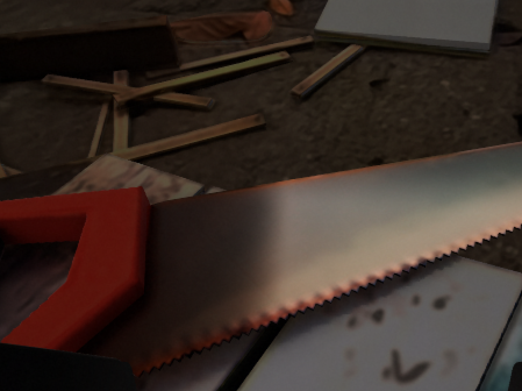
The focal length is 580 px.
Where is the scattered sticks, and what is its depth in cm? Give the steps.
Location: (298, 43)
Opposite edges: (180, 68), (313, 40)
Span in the image = sqrt((313 - 180)^2 + (68 - 40)^2) = 136 px
Real span ≈ 21.8 cm
Depth = focal length * real span / span in the image = 580 * 21.8 / 136 = 93.0 cm
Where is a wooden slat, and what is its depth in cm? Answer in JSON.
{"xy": [99, 86], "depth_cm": 87.9}
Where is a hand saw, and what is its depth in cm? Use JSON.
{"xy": [279, 250], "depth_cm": 26.0}
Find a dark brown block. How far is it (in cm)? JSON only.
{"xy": [7, 66], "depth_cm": 91.7}
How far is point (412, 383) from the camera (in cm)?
21.4
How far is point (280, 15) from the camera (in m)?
1.04
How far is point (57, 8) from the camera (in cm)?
107.7
